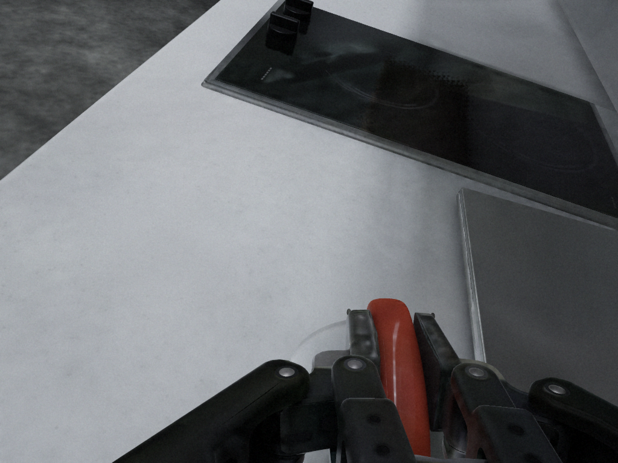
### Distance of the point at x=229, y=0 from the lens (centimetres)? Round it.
The distance from the camera to the point at x=229, y=0 is 64 centimetres.

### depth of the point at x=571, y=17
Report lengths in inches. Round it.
From the viewpoint of this photo, the point at x=571, y=17 is 39 inches away.

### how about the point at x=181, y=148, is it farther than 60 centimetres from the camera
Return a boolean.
False

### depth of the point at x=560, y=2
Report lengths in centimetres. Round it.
The depth of the point at x=560, y=2 is 108 centimetres.

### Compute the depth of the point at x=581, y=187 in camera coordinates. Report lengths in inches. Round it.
Seen from the camera, the point at x=581, y=187 lies at a depth of 20 inches.

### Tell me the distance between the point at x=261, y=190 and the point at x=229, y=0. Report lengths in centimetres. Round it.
The straight-line distance between the point at x=261, y=190 and the point at x=229, y=0 is 39 centimetres.

